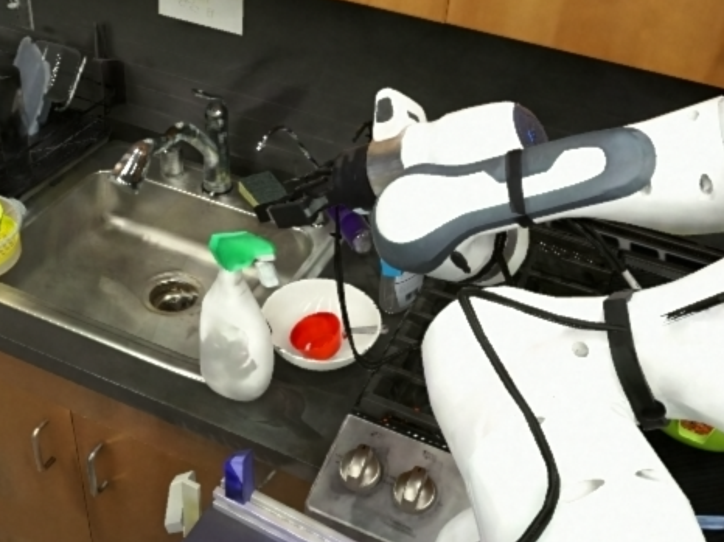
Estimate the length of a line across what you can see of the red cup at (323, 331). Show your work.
True size: about 8.1 cm
Edges: (301, 354), (338, 317)
Apparent size = sqrt((338 - 301)^2 + (354 - 317)^2) = 52 px
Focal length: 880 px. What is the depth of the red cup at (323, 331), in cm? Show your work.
Depth = focal length * true size / apparent size = 880 * 8.1 / 52 = 137.1 cm
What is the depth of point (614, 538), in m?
0.44
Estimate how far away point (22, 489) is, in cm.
161.5
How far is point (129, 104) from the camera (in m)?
1.81
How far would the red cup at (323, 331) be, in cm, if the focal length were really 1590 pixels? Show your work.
Depth = focal length * true size / apparent size = 1590 * 8.1 / 52 = 247.7 cm
